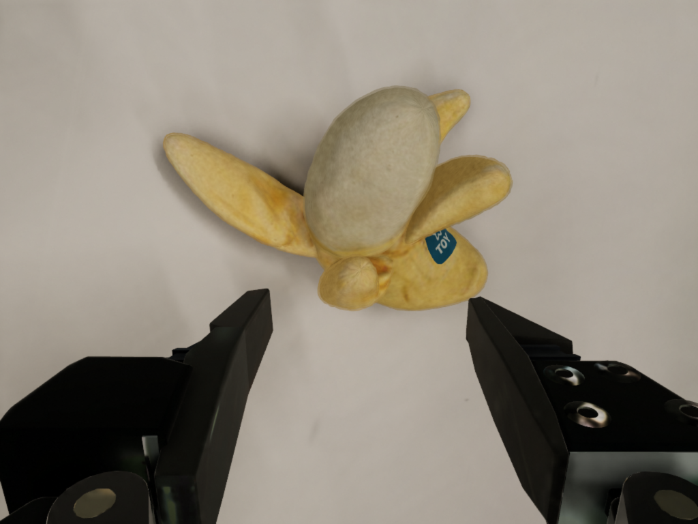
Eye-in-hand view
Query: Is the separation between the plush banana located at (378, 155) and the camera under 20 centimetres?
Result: yes
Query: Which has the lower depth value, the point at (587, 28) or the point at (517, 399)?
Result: the point at (517, 399)
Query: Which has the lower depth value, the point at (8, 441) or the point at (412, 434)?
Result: the point at (8, 441)
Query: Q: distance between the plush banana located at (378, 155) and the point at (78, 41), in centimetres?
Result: 10.4 centimetres
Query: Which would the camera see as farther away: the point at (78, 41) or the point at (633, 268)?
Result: the point at (633, 268)
